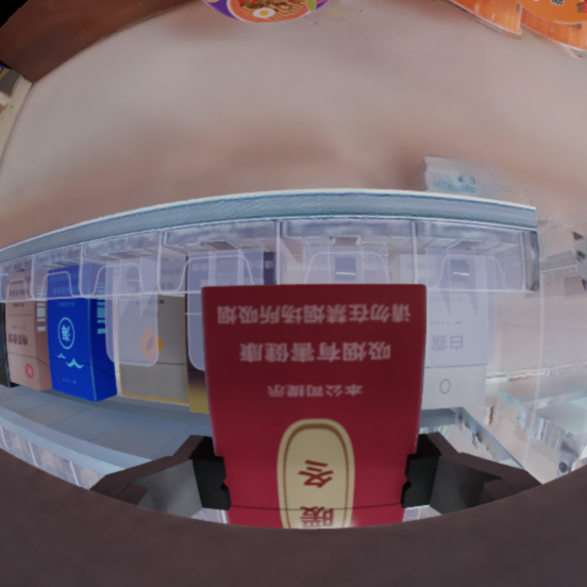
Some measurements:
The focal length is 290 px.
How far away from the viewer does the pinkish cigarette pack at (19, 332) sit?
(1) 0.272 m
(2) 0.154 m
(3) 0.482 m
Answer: 2
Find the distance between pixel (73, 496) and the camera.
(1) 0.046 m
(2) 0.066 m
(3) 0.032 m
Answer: 3
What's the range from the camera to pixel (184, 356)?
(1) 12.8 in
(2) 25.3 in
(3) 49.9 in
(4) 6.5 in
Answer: 4
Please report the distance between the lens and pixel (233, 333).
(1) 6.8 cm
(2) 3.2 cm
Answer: 1
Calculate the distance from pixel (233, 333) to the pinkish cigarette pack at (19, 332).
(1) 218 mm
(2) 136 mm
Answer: 1
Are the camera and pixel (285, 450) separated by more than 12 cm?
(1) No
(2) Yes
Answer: 1
